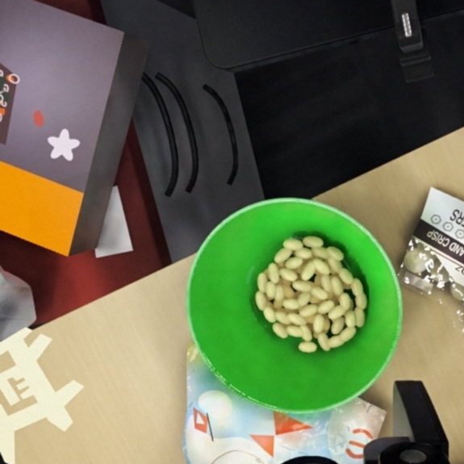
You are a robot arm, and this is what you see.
Tell me the along-axis distance from the gripper's tips to the peanuts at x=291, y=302. -> 35.9 centimetres
What's the fingertip-to-target distance if the target is the surface at x=459, y=186? -> 36.9 centimetres
how far sideways is the peanuts from the tool tip -> left by 5.0 centimetres
Lateral offset direction of the surface at x=445, y=372 relative to the TCP: left or right? -> right
